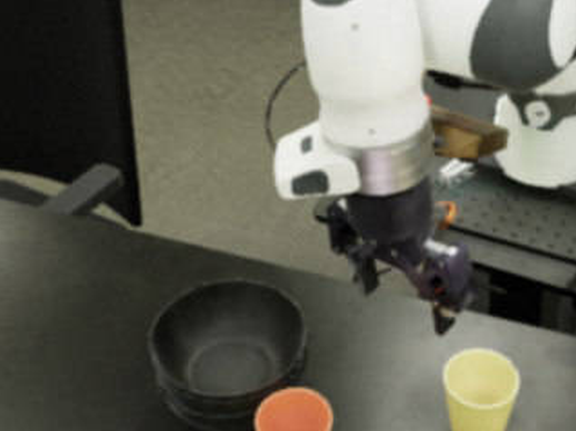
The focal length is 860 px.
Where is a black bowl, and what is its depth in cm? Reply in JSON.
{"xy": [250, 319], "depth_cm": 100.9}
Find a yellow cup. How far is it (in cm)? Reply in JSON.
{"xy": [484, 413], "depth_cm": 85.9}
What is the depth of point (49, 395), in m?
0.999
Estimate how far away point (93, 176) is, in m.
1.449
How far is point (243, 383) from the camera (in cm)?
95.3
